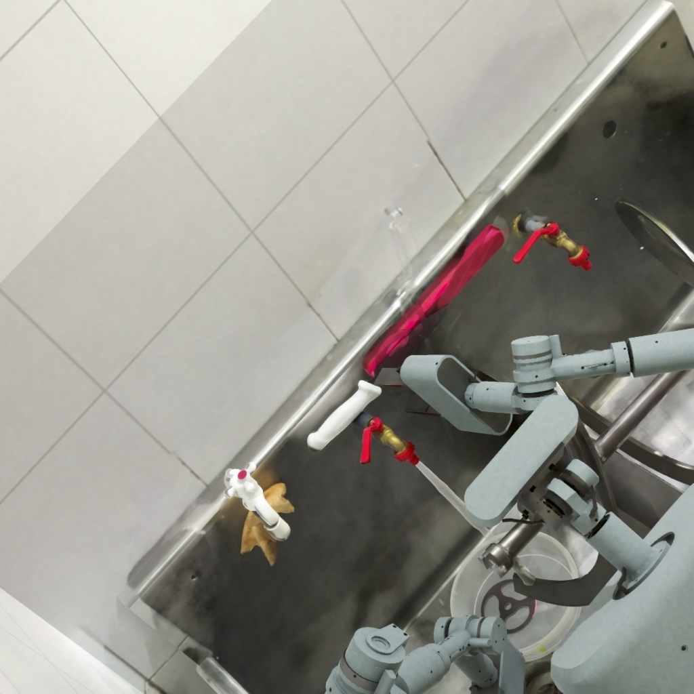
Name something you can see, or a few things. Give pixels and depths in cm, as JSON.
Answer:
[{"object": "pinkish-red bar", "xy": [465, 273], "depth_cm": 234.5}, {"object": "white tap handle", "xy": [236, 484], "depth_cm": 206.7}, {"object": "dark wheel plate", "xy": [514, 605], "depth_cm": 252.0}, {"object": "brass tap", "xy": [543, 232], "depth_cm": 230.1}]

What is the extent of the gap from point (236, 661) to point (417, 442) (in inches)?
17.93

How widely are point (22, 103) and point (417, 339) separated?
0.77m

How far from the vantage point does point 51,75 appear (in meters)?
1.84

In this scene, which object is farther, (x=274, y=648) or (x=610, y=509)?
(x=274, y=648)

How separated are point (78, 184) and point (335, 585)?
86.6 cm

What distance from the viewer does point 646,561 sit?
1.51 m

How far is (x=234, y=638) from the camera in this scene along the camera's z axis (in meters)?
2.37

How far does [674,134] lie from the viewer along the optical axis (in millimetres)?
2543

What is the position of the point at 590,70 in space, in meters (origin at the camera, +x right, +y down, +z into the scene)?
(0.391, -0.444, 2.413)

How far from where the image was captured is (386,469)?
243.3 centimetres

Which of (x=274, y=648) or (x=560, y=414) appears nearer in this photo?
(x=560, y=414)

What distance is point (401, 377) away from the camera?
213.6 cm

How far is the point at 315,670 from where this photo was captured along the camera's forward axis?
250.8 centimetres

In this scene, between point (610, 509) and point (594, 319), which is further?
point (594, 319)

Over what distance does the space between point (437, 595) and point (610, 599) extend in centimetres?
109.6

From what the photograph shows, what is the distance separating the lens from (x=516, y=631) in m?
2.50

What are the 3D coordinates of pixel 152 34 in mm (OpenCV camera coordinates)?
(-247, -397, 1909)
